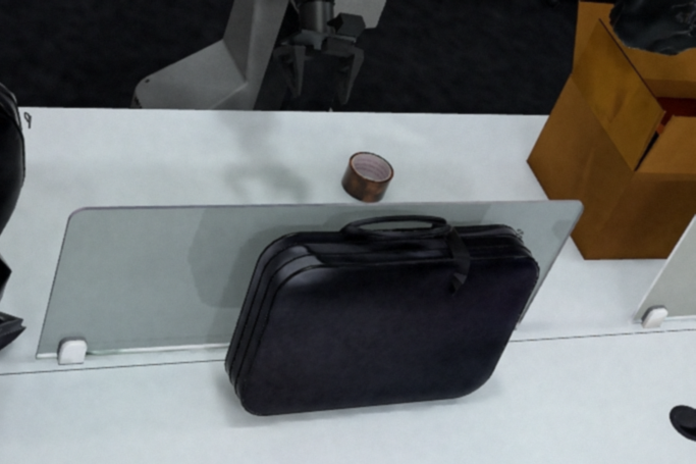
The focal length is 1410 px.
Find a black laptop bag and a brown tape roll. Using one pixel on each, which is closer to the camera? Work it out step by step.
Black laptop bag: at (316, 340), depth ≈ 202.3 cm
Brown tape roll: at (367, 190), depth ≈ 254.7 cm
Depths: 202.3 < 254.7
Closer to the camera: black laptop bag
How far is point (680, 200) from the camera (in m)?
2.584
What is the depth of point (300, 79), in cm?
221.1
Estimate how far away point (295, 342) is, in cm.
200.8
